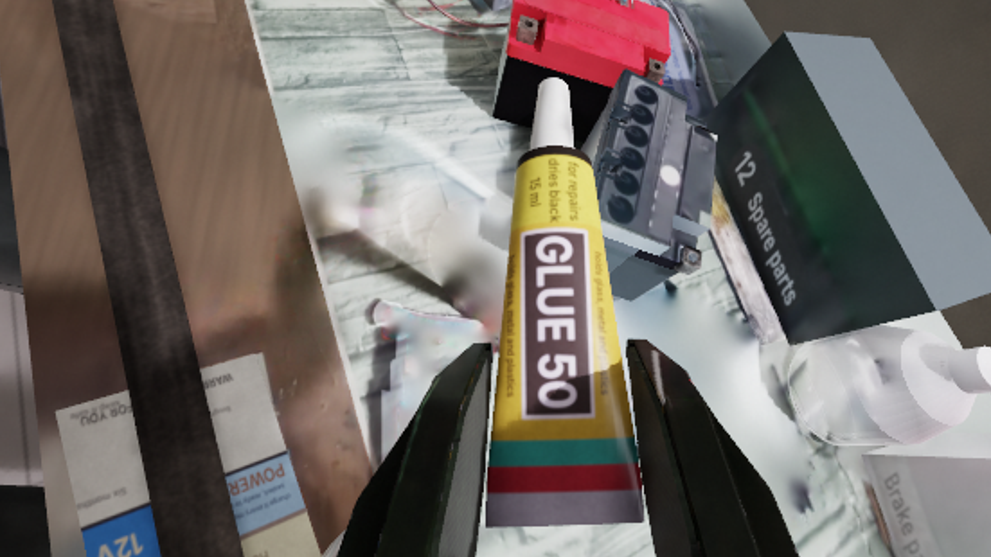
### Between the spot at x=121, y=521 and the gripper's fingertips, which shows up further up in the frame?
The gripper's fingertips

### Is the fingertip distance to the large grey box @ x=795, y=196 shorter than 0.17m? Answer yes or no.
No

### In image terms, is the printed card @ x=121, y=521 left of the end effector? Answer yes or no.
Yes

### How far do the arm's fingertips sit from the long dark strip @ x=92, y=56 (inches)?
14.1in

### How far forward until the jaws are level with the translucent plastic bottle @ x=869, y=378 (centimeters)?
10.9cm

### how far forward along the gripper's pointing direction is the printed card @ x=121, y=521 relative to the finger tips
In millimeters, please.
17mm

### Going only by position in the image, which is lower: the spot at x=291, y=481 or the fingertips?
The spot at x=291, y=481

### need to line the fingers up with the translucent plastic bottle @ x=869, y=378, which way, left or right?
Right

